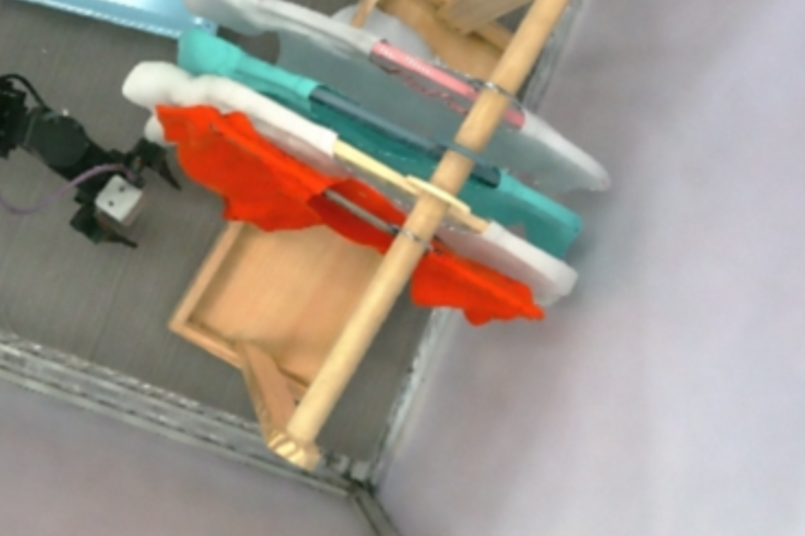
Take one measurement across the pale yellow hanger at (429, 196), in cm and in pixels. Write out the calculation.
Real size ≈ 16.8 cm
Edges: (334, 144), (487, 228)
Apparent size = √((487 - 334)² + (228 - 144)²) = 175 px
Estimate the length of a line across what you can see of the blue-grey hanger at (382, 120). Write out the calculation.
Real size ≈ 19.8 cm
Edges: (313, 87), (500, 178)
Apparent size = √((500 - 313)² + (178 - 87)²) = 208 px
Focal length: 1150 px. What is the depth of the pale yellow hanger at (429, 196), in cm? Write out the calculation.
Depth = focal length · real size / apparent size = 1150 · 16.8 / 175 = 110.4 cm
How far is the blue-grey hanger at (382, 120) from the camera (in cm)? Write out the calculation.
Depth = focal length · real size / apparent size = 1150 · 19.8 / 208 = 109.5 cm
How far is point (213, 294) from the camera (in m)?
1.540
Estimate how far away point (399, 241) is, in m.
1.009
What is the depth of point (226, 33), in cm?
151.5
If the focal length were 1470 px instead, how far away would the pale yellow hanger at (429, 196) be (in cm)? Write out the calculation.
Depth = focal length · real size / apparent size = 1470 · 16.8 / 175 = 141.1 cm
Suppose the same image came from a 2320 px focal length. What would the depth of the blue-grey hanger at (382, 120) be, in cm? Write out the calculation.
Depth = focal length · real size / apparent size = 2320 · 19.8 / 208 = 220.8 cm
